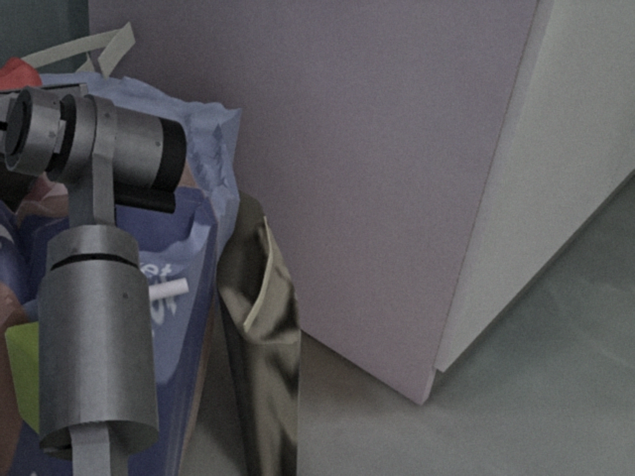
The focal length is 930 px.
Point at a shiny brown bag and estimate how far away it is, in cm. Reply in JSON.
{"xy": [275, 316], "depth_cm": 83.6}
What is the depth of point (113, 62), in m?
1.025
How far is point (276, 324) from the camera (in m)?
0.834
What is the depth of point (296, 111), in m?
0.990
